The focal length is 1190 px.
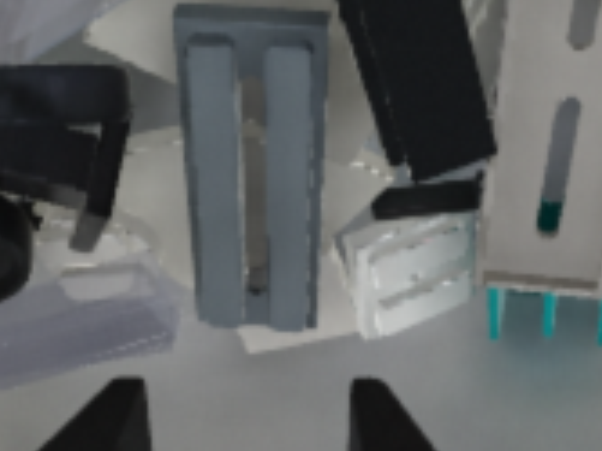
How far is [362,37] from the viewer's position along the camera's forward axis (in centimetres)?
11.9

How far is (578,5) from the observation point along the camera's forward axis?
131 mm

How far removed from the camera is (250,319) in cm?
15.5

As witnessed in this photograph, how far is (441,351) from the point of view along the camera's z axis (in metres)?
0.160

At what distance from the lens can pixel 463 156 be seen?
12.7cm

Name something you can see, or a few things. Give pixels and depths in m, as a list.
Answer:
- grey slotted bar [297, 73]: 0.124 m

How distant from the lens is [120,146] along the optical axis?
136 millimetres

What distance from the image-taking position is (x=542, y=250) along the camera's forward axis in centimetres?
13.7

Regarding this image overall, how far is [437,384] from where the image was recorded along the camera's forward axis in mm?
156
